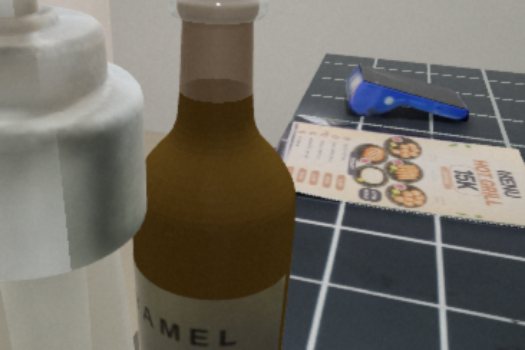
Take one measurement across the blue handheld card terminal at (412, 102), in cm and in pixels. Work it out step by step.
Actual span: about 18.5 cm
Edge pixels: (345, 86), (469, 117)
Span in pixels = sqrt((469 - 345)^2 + (117 - 86)^2) = 128 px
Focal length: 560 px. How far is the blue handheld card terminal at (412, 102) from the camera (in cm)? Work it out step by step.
Distance from the camera = focal length * actual span / span in pixels = 560 * 18.5 / 128 = 80.9 cm
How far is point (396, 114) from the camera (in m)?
0.86
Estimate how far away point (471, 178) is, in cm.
67.3
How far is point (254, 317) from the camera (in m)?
0.24
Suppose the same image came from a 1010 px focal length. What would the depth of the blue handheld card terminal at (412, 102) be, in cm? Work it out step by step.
Distance from the camera = focal length * actual span / span in pixels = 1010 * 18.5 / 128 = 146.0 cm
